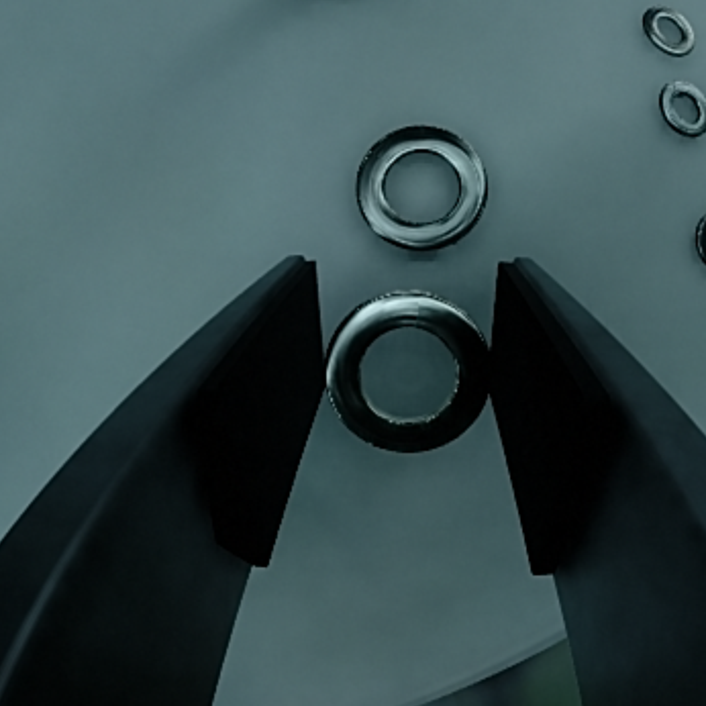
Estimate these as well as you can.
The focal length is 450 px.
I want to know how far the point at (x=31, y=413) is from the large metal washer at (x=456, y=415). (in cm) Digits only.
Answer: 17.4
Depth estimate for the large metal washer at (x=456, y=415), please. (in cm) Digits only.
Answer: 9.5
Which is further off, the point at (x=702, y=3) or the point at (x=56, y=698)?
Answer: point at (x=702, y=3)
How distant is the point at (x=256, y=682) from the point at (x=103, y=219)? (in cm) Digits only.
Answer: 21.3
The point at (x=31, y=413) is how far from the camera? (in cm) Digits only.
Answer: 15.8
what is distance of the point at (x=103, y=219) to the camera
(in cm) Digits only.
Answer: 13.5
The point at (x=664, y=400): less than 1 centimetre from camera?
Answer: no
